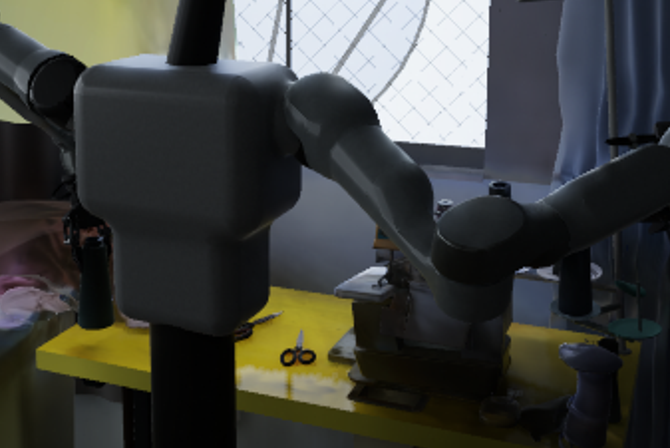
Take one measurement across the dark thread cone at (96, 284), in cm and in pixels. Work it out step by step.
Real size ≈ 18.5 cm
Edge pixels: (96, 236), (96, 330)
Apparent size = 330 - 236 = 94 px
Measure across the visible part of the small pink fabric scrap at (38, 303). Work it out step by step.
Real size ≈ 13.7 cm
Edge pixels: (0, 303), (65, 303)
Apparent size = 65 - 0 = 65 px
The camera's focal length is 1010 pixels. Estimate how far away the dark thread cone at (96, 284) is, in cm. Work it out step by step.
Distance = focal length · real size / apparent size = 1010 · 18.5 / 94 = 198.8 cm
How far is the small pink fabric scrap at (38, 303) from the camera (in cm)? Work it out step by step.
Distance = focal length · real size / apparent size = 1010 · 13.7 / 65 = 212.9 cm
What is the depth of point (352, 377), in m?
1.854
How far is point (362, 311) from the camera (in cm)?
184.5
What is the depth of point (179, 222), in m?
1.404
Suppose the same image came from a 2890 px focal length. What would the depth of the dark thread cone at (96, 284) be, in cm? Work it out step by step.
Distance = focal length · real size / apparent size = 2890 · 18.5 / 94 = 568.8 cm
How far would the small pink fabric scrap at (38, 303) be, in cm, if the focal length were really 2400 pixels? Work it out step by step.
Distance = focal length · real size / apparent size = 2400 · 13.7 / 65 = 505.8 cm
